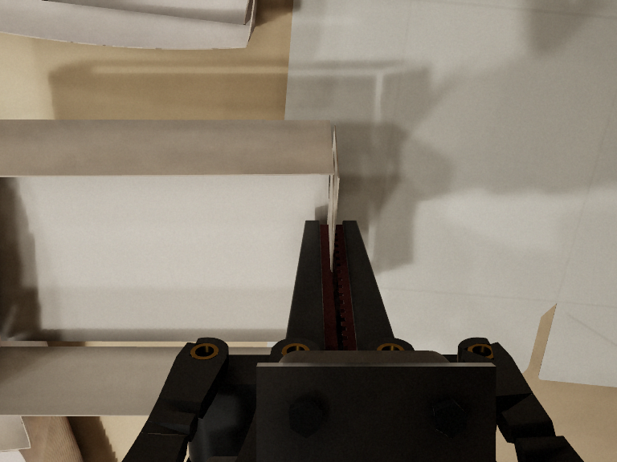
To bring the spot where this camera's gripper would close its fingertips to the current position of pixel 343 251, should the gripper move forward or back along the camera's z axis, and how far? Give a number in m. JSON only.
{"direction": "back", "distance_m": 0.021}

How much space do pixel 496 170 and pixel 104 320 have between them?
16.0 centimetres

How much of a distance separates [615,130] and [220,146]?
6.26 inches

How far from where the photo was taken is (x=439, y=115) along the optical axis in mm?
261

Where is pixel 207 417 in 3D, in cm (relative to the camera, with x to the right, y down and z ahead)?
(-2.2, 4.0, 14.7)

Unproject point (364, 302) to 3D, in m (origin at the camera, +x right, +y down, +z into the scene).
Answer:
(0.014, 0.018, 0.174)

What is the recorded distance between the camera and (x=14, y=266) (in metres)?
0.238

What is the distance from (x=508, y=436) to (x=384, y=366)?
6.1 cm

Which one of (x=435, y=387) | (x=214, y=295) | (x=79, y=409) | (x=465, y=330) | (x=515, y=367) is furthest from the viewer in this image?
(x=465, y=330)

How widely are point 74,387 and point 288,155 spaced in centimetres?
10.9

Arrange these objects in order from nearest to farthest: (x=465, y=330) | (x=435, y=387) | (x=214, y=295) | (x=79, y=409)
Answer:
1. (x=435, y=387)
2. (x=79, y=409)
3. (x=214, y=295)
4. (x=465, y=330)

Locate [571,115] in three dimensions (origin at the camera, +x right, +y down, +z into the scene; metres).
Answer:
(0.100, -0.044, 0.261)

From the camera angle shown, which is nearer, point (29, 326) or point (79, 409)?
point (79, 409)

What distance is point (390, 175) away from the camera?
27.1 cm

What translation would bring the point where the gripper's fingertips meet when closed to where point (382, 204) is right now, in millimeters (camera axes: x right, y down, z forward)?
(22, -19, 53)

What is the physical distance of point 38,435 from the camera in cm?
29.5

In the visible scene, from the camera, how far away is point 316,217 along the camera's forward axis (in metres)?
0.230

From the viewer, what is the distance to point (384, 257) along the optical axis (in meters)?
0.287

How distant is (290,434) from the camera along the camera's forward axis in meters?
0.077

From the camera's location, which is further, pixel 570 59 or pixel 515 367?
pixel 570 59

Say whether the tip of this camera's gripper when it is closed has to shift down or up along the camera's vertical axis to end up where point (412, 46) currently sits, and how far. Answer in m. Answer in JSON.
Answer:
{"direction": "up", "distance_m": 0.076}

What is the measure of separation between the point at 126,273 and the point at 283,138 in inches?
3.17

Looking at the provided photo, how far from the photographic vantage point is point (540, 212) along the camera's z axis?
0.278 metres

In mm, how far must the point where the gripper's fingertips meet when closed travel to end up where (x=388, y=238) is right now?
65

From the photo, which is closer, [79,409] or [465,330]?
[79,409]

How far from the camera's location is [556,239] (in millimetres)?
284

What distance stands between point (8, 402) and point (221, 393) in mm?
109
